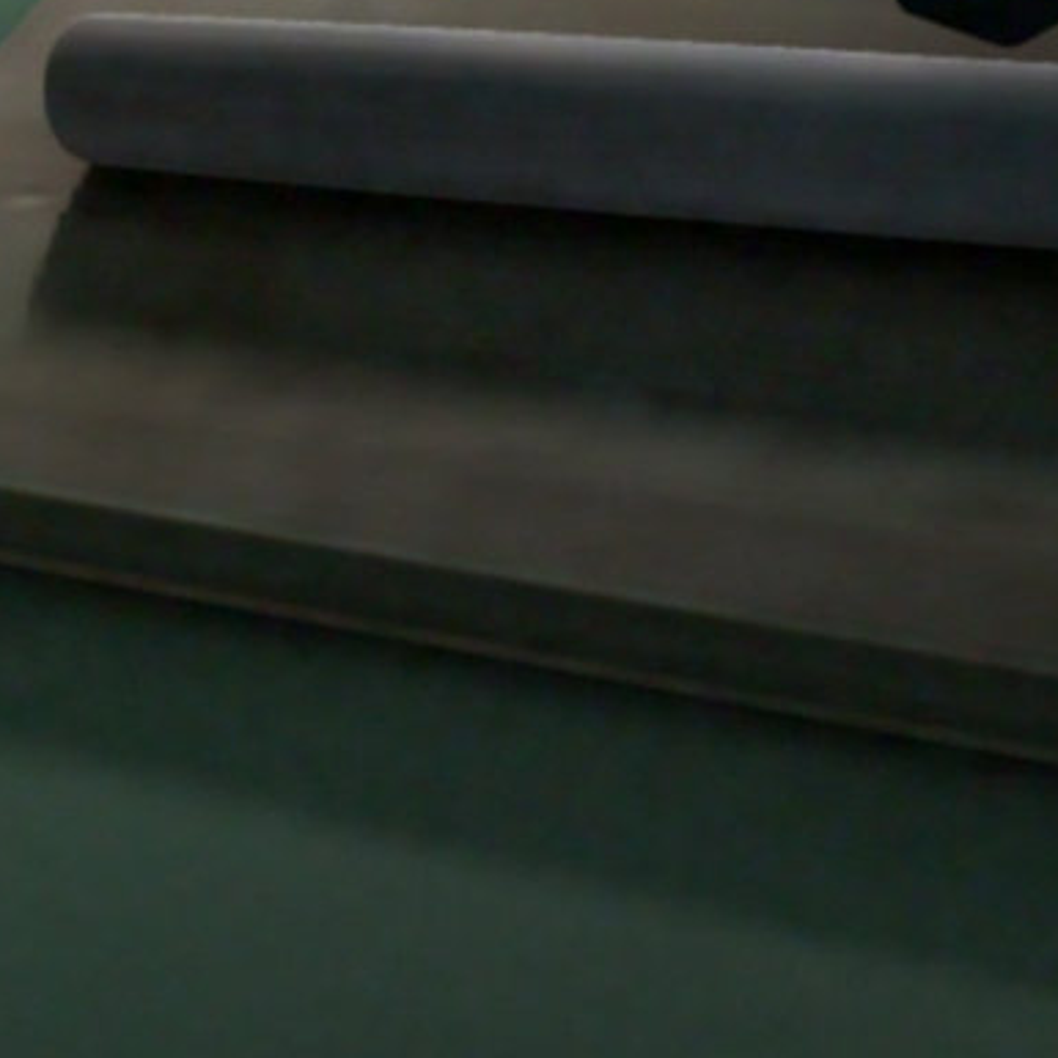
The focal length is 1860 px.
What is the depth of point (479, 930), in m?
0.221
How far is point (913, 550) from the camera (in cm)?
23.5
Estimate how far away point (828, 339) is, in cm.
26.6
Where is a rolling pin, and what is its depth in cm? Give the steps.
Position in the image: (680, 105)
Edge pixels: (804, 227), (816, 49)
Apparent span = sqrt((816 - 804)**2 + (227 - 49)**2) = 178 px
True span ~ 2.6 cm
Distance from the camera = focal length * true span / apparent span = 1860 * 2.6 / 178 = 27.2 cm
